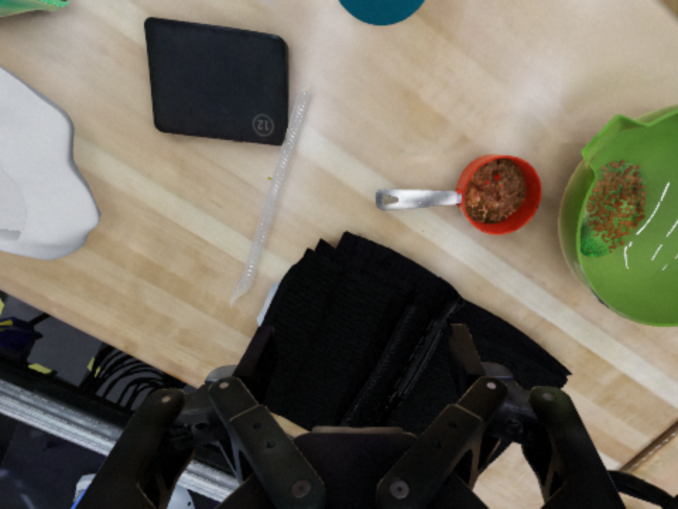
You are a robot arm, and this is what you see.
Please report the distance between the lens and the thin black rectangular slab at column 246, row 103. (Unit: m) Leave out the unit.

0.339

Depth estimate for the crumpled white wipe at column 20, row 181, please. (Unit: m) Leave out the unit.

0.354

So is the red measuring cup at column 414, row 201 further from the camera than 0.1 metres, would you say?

yes

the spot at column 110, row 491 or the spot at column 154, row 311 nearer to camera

spot at column 110, row 491

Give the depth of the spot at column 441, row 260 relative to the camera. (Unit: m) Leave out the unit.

0.385

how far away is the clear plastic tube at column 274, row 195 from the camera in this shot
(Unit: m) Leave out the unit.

0.363

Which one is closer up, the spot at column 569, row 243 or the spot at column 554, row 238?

spot at column 569, row 243

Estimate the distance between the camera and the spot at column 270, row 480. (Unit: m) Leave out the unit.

0.099

